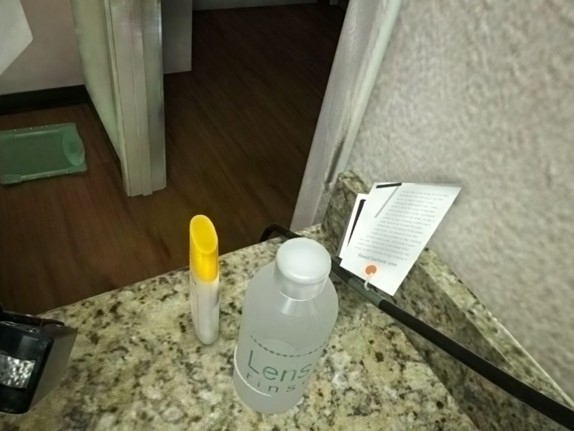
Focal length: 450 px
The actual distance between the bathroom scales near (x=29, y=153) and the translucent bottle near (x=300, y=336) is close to one hundred seventy-one centimetres.
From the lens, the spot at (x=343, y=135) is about forty-two centimetres away.
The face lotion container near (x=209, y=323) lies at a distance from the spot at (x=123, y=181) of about one hundred thirty-eight centimetres.
